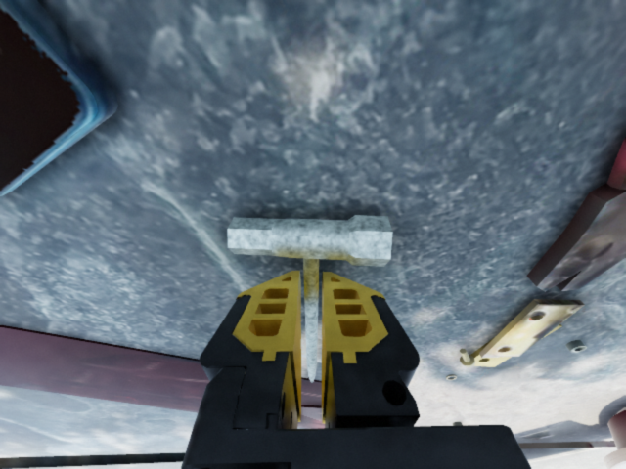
### Distance of the stained metal bracket plate at [545, 318] from the lens? Roughly is fine. Answer in a sentence.
Relative to the camera, the stained metal bracket plate at [545, 318] sits at a depth of 16 cm.

### depth check: the surface at [232, 379] vs the surface at [81, 119], which is farther
Answer in a sentence.
Of the surface at [232, 379] and the surface at [81, 119], the one with the larger depth is the surface at [81, 119].

### How distant is the stained metal bracket plate at [545, 318] from the surface at [236, 354]? Roughly is fine. Answer in a sentence.
Measured point to point, the surface at [236, 354] and the stained metal bracket plate at [545, 318] are 19 cm apart.

### Please determine how far apart the surface at [288, 241] and the surface at [358, 234] are. Roughly is fine. Answer in a sentence.
A string stretched from the surface at [288, 241] to the surface at [358, 234] would measure 3 cm.

### At what distance from the camera does the surface at [1, 132] appear? Roughly is fine. Answer in a sentence.
Looking through the camera, the surface at [1, 132] is about 9 cm away.

### What's the camera depth reading for the surface at [288, 241]? Roughly is fine. Answer in a sentence.
The surface at [288, 241] appears at a camera distance of 10 cm.

### How far does the camera sit from the surface at [236, 354]? Roughly is fine. Answer in a sentence.
From where the picture was taken, the surface at [236, 354] is about 7 cm away.

